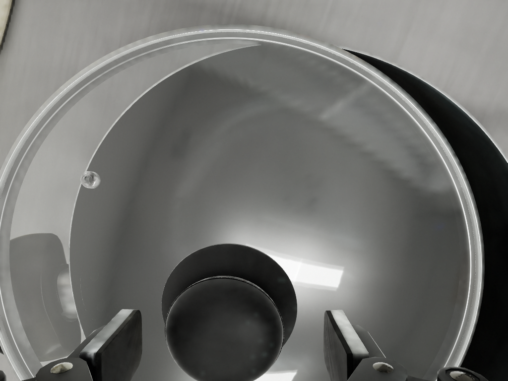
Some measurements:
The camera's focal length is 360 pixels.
Operator: Which way must you shift to be aligned with the spot at pixel column 494, row 116: left or right?
Robot: The spot at pixel column 494, row 116? right.
Operator: Tell me whether the jaws would still fall short of the spot at pixel column 105, row 59 once pushed 0.03 m along their axis. True or false?
Robot: False.
Operator: In the gripper's frame of reference, is the spot at pixel column 42, row 72 up or down from the jaws' axis, and how much? A rough figure will do.
Robot: Looks like 0.15 m up.
Operator: what correction lines the end effector up with the spot at pixel column 105, row 59? horizontal and vertical
A rough figure will do.
Robot: The move is 0.06 m left and 0.11 m up.
Operator: What's the left-right separation from the fingertips to the spot at pixel column 42, row 72? A rough figure will do.
Robot: Approximately 0.18 m left.
Operator: From this vantage point, how far off is the spot at pixel column 494, row 116? A rough figure will do.
Robot: 0.25 m from the camera.
Operator: Measure how far the spot at pixel column 494, row 116 sits above or below the gripper's centerline in the wrist view. A rough figure will do.
Robot: Around 0.10 m up, I think.
Operator: how far ahead of the gripper tips is the spot at pixel column 42, row 72 along its axis
A rough figure will do.
Robot: Around 0.18 m to go.
